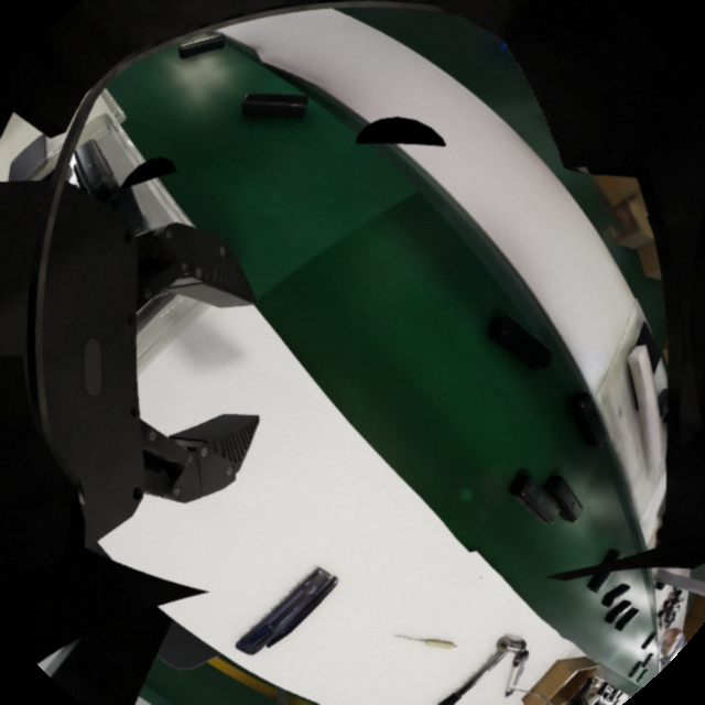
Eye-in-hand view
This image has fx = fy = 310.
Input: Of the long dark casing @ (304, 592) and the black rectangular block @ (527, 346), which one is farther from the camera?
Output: black rectangular block
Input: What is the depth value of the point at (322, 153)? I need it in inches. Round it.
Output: 14
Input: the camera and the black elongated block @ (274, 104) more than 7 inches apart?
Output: Yep.
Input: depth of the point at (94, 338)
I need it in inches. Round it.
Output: 2
